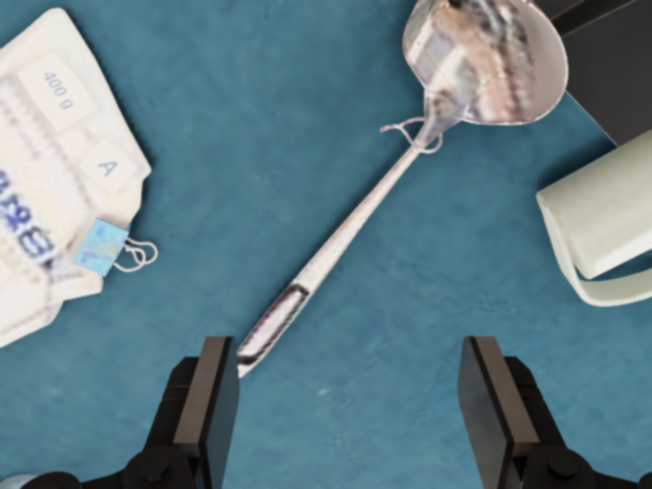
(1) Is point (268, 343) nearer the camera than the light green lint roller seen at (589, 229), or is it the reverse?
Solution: The light green lint roller seen at (589, 229) is nearer.
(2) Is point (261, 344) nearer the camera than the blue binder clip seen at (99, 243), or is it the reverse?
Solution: The blue binder clip seen at (99, 243) is nearer.
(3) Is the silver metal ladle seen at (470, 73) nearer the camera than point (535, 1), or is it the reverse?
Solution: The silver metal ladle seen at (470, 73) is nearer.
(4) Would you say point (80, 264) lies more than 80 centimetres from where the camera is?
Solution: No
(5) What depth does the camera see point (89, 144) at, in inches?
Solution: Somewhere near 11.6 inches.
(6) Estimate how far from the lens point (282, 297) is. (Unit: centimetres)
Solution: Roughly 33.8 centimetres from the viewpoint.
